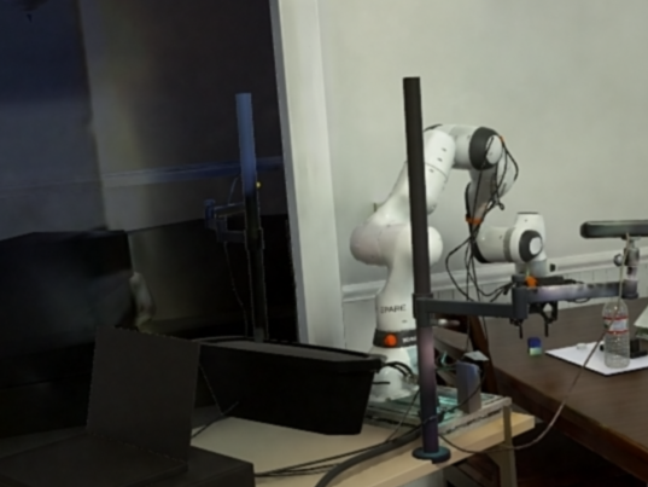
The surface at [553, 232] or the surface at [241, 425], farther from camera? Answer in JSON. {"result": "surface at [553, 232]"}
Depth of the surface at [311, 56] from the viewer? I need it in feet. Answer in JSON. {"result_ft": 10}
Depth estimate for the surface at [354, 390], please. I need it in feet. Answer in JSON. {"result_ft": 7}
